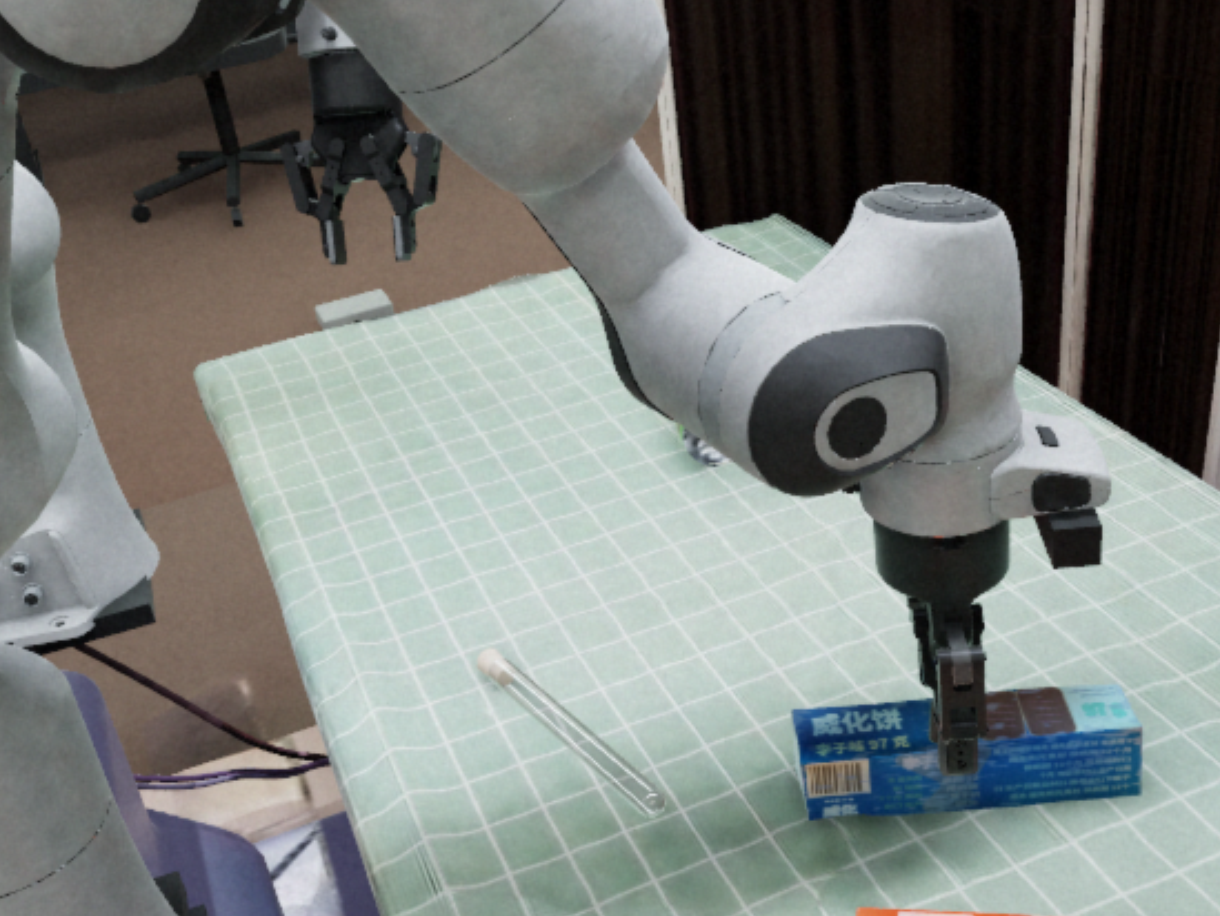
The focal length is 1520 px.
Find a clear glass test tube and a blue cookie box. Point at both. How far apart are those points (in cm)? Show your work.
Clear glass test tube: at (574, 737), depth ≈ 100.9 cm
Blue cookie box: at (1023, 765), depth ≈ 91.3 cm
Difference in the image plane ≈ 27.0 cm
Depth difference = 100.9 − 91.3 = 9.6 cm
Straight-line distance = √(difference in the image plane² + depth difference²) = √(27.0² + 9.6²) = 28.7 cm
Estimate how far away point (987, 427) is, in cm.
78.4
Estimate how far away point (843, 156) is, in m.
1.820
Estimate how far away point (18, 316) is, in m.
1.116
